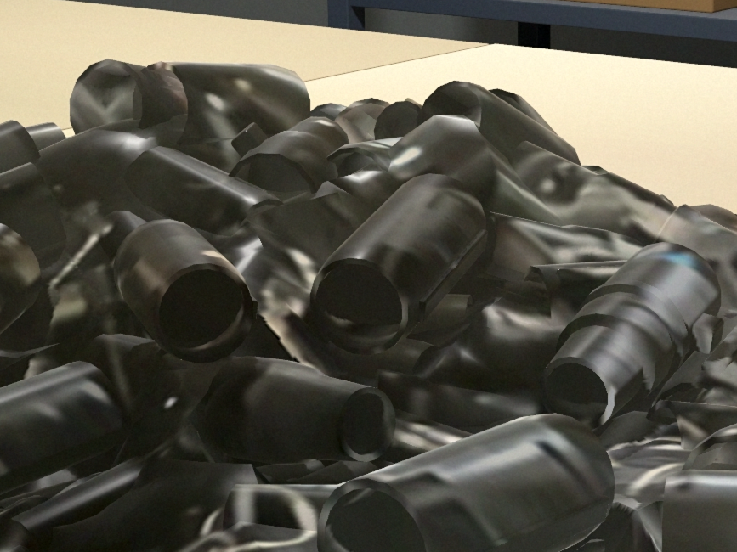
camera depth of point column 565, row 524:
370 mm.
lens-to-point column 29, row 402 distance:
451 mm.
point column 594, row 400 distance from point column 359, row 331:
55 mm.
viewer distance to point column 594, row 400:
451 mm.
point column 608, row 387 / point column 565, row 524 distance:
73 mm.
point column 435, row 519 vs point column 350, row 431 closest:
Point column 435, row 519.
